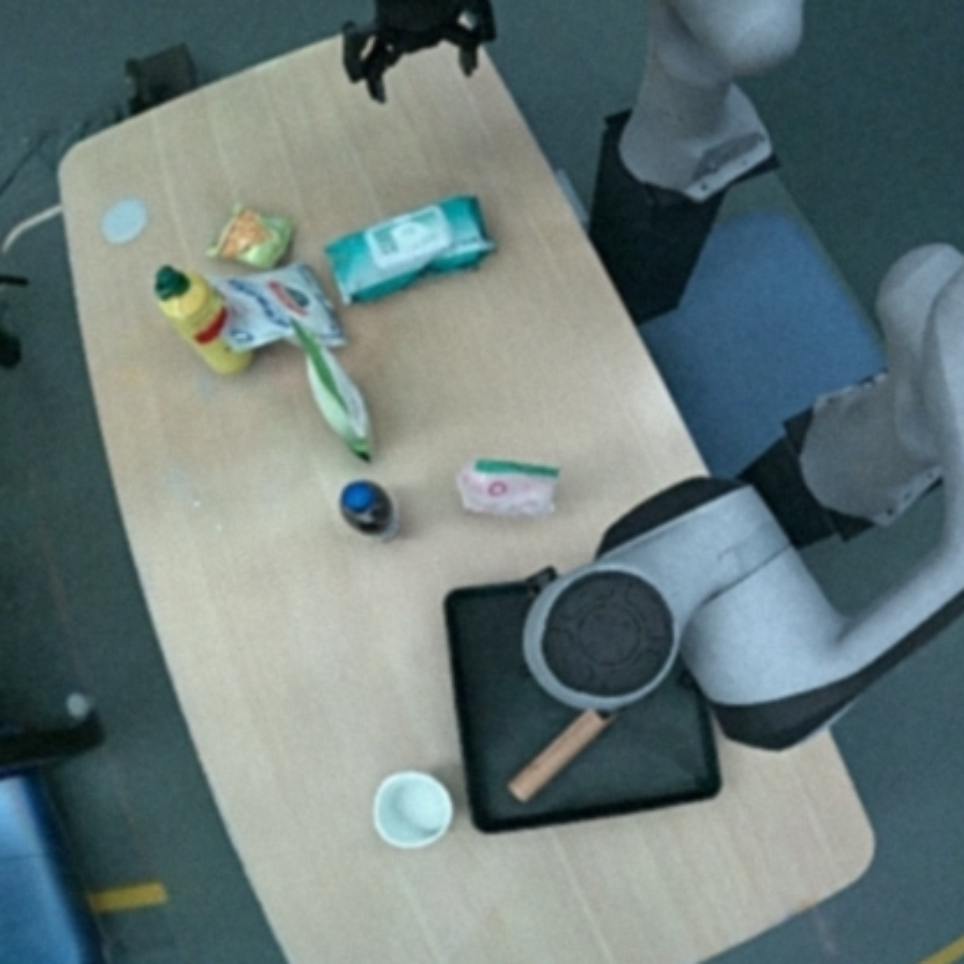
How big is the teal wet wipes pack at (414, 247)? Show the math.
Real span ≈ 20.3 cm
Edge pixels: (334, 274), (484, 224)
Span in pixels = sqrt((484 - 334)^2 + (274 - 224)^2) = 158 px
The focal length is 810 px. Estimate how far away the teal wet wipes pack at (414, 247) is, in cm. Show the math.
Depth = focal length * real span / span in pixels = 810 * 20.3 / 158 = 104.1 cm
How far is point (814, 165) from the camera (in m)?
1.96
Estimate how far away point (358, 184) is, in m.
1.09
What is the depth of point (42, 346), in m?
1.79
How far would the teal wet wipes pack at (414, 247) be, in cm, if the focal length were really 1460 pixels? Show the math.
Depth = focal length * real span / span in pixels = 1460 * 20.3 / 158 = 187.6 cm
